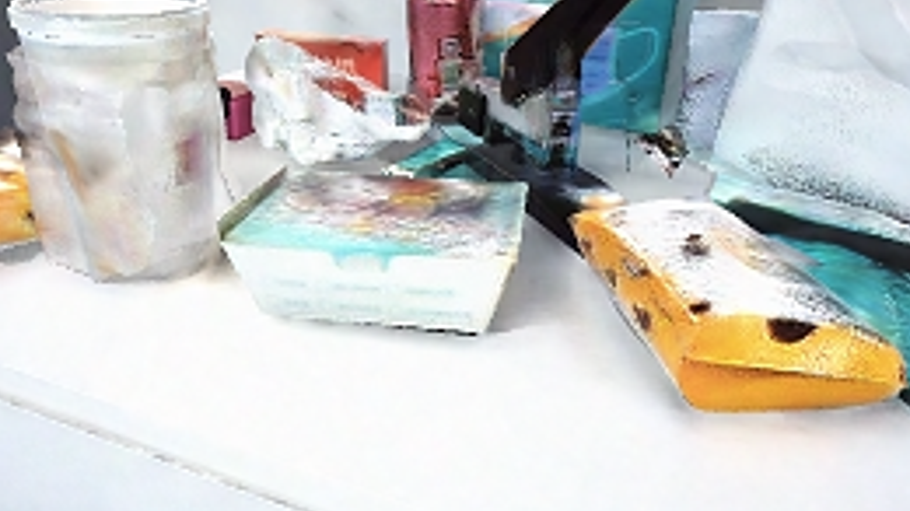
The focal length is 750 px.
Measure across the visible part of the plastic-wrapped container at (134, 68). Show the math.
True size ≈ 9.4 cm
Edges: (21, 152), (223, 117)
Size in the image = sqrt((223 - 21)^2 + (152 - 117)^2) = 205 px
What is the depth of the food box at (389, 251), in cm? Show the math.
True size ≈ 13.2 cm
Edges: (217, 238), (517, 261)
Size in the image = sqrt((517 - 217)^2 + (261 - 238)^2) = 301 px
Distance = focal length * true size / size in the image = 750 * 13.2 / 301 = 32.9 cm
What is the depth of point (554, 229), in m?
0.44
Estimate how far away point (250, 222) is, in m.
0.35
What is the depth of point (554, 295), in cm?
37.5
